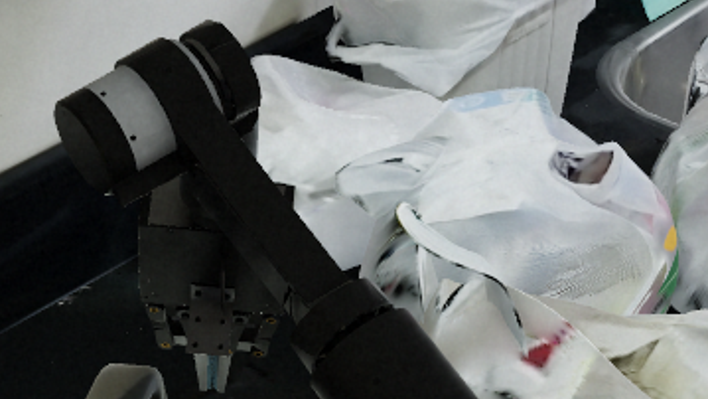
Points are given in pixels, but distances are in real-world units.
Q: How far is it from point x=568, y=368 over to point x=503, y=358?
A: Roughly 4 cm.
Q: camera to point x=681, y=326 distance pls
A: Roughly 172 cm.
Q: How distant is point x=568, y=241 from point x=677, y=257?
A: Roughly 13 cm.
Q: need distance point x=681, y=326 to point x=269, y=79
A: Roughly 46 cm.
Q: Would you say point x=503, y=358 or point x=269, y=79 is farther from the camera?
A: Point x=269, y=79.
Q: depth from camera for point x=677, y=257
A: Roughly 190 cm.
Q: Depth estimate for point x=568, y=368, please.
A: Roughly 164 cm.
